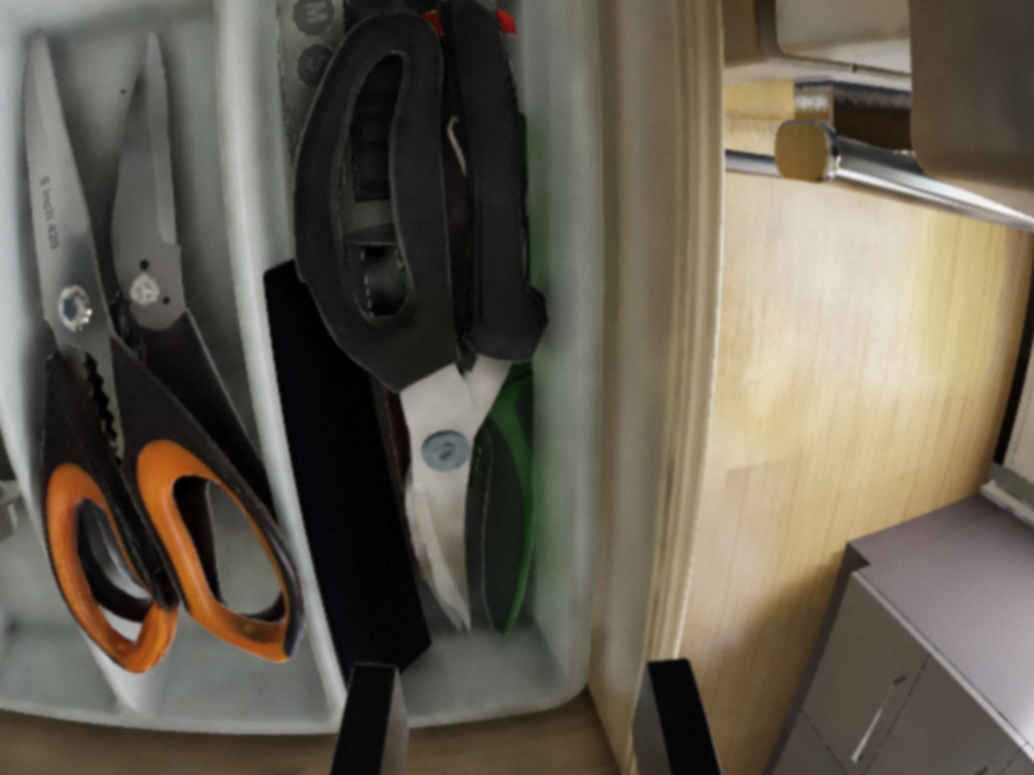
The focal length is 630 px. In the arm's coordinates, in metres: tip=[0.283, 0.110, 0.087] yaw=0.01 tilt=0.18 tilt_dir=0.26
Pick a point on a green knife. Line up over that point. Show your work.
Green knife: pixel (505, 427)
Spot straight below the gripper: (452, 420)
Gap right in the picture ≈ 0.020 m
Gap up in the picture ≈ -0.009 m
Picture right, in the arm's axes = (cos(yaw), sin(yaw)) = (cos(0.01), sin(0.01)) = (1.000, 0.010)
Picture up, in the arm's axes = (-sin(yaw), cos(yaw)) = (-0.010, 1.000)
Move = gap right · picture right + gap up · picture up = 0.020 · (1.000, 0.010) + (-0.009) · (-0.010, 1.000) = (0.020, -0.009) m
Goal = tip + move = (0.283, 0.110) + (0.020, -0.009) = (0.303, 0.101) m
Distance to move = √(0.020² + (-0.009)²) = 0.022 m
Lined up already (within 0.02 m)? 0.022 ≥ 0.02, so no
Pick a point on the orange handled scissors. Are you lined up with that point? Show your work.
Orange handled scissors: pixel (61, 242)
Spot straight below the gripper: (452, 420)
Gap right in the picture ≈ -0.121 m
Gap up in the picture ≈ 0.067 m
Picture right, in the arm's axes = (cos(yaw), sin(yaw)) = (cos(0.01), sin(0.01)) = (1.000, 0.010)
Picture up, in the arm's axes = (-sin(yaw), cos(yaw)) = (-0.010, 1.000)
Move = gap right · picture right + gap up · picture up = -0.121 · (1.000, 0.010) + 0.067 · (-0.010, 1.000) = (-0.122, 0.066) m
Goal = tip + move = (0.283, 0.110) + (-0.122, 0.066) = (0.161, 0.176) m
Distance to move = √((-0.122)² + 0.066²) = 0.139 m
Lined up (within 0.02 m)? 0.139 ≥ 0.02, so no
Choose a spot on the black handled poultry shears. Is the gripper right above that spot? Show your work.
Black handled poultry shears: pixel (472, 126)
Spot straight below the gripper: (452, 420)
Gap right in the picture ≈ 0.007 m
Gap up in the picture ≈ 0.093 m
Picture right, in the arm's axes = (cos(yaw), sin(yaw)) = (cos(0.01), sin(0.01)) = (1.000, 0.010)
Picture up, in the arm's axes = (-sin(yaw), cos(yaw)) = (-0.010, 1.000)
Move = gap right · picture right + gap up · picture up = 0.007 · (1.000, 0.010) + 0.093 · (-0.010, 1.000) = (0.006, 0.093) m
Goal = tip + move = (0.283, 0.110) + (0.006, 0.093) = (0.289, 0.203) m
Distance to move = √(0.006² + 0.093²) = 0.093 m
Lined up (within 0.02 m)? 0.093 ≥ 0.02, so no
